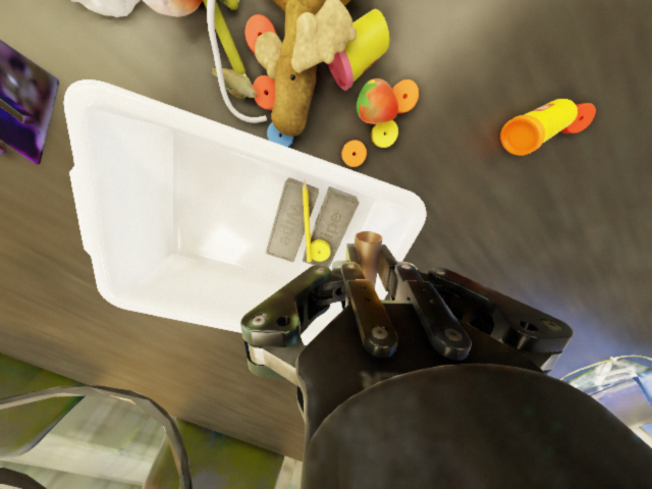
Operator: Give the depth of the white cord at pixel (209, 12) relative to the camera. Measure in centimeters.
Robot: 18.6
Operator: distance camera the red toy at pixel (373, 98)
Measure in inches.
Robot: 8.9
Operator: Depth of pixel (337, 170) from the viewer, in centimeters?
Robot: 20.6
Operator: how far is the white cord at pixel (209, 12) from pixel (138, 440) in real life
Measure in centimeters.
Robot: 193.5
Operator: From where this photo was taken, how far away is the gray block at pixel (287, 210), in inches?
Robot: 11.7
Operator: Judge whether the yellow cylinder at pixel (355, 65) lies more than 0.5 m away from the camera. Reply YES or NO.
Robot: NO
